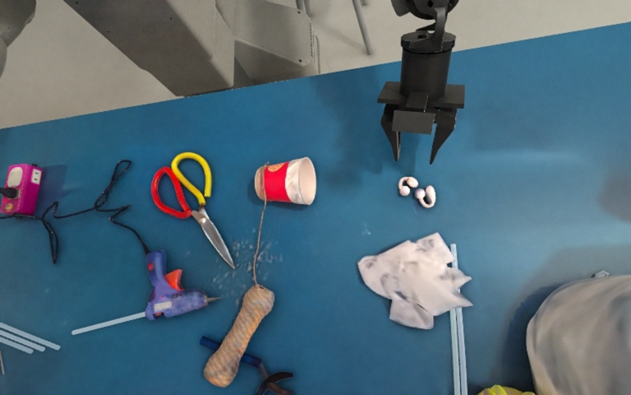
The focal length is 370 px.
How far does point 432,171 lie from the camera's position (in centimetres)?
57.0

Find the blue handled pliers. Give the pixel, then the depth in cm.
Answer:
(278, 376), 53.3 cm

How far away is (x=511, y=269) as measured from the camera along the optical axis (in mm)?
510

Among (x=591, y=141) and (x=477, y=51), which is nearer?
(x=591, y=141)

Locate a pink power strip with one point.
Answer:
[22, 204]

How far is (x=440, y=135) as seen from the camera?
1.528ft

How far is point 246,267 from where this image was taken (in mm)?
596

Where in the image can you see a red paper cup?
[285,175]

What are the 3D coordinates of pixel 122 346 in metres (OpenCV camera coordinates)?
(-0.320, 0.246, 0.608)

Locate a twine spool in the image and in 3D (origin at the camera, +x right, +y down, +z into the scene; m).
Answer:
(232,350), at (-0.118, 0.217, 0.522)

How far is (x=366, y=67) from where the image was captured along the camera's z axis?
0.643 metres

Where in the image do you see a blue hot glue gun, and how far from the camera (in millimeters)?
(170,290), 592 millimeters

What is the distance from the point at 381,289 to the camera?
1.750 ft

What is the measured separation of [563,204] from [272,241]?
0.430 m

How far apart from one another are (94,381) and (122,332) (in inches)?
3.35

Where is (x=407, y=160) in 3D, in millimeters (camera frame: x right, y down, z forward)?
(145, -59, 583)

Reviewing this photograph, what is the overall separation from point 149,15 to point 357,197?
52.0 cm

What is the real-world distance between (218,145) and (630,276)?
0.614 m

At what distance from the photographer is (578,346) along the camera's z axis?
0.383m

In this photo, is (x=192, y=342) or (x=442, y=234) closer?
(x=442, y=234)

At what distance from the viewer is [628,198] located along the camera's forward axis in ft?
1.642

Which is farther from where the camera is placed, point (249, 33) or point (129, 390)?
point (249, 33)

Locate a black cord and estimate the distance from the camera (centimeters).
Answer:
(54, 259), 66.8 centimeters
